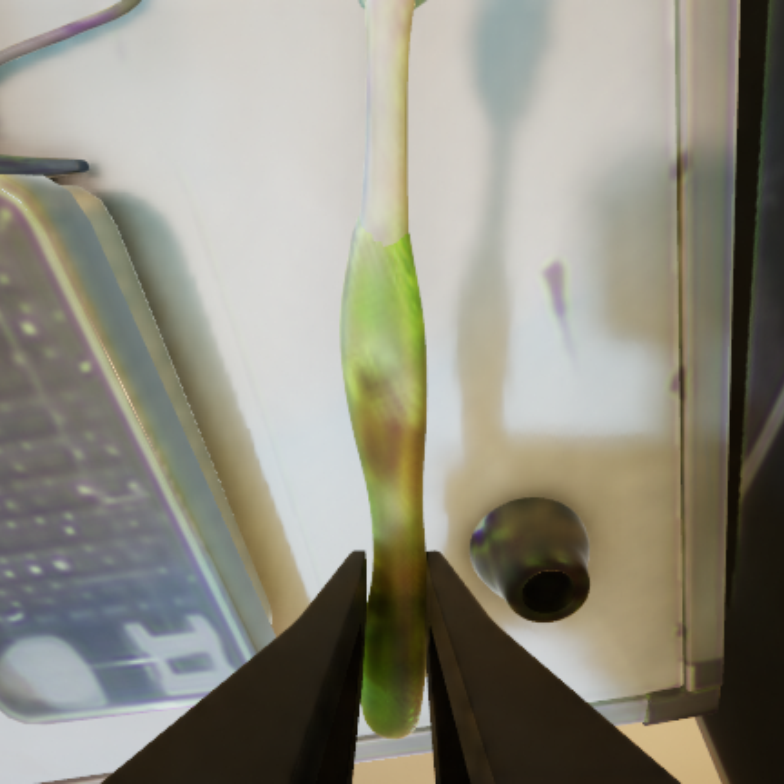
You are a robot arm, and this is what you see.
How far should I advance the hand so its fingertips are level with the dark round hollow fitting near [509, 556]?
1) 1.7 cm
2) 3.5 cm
2
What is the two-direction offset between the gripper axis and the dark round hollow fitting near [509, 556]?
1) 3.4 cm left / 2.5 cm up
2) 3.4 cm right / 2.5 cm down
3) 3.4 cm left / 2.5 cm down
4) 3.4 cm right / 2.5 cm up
2
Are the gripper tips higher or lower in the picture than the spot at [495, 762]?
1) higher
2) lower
1
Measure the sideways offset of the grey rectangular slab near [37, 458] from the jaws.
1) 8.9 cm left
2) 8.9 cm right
1
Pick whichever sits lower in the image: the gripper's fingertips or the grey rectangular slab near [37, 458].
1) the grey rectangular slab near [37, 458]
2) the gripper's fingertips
2
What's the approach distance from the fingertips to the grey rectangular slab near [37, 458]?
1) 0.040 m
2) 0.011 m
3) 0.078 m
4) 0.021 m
4
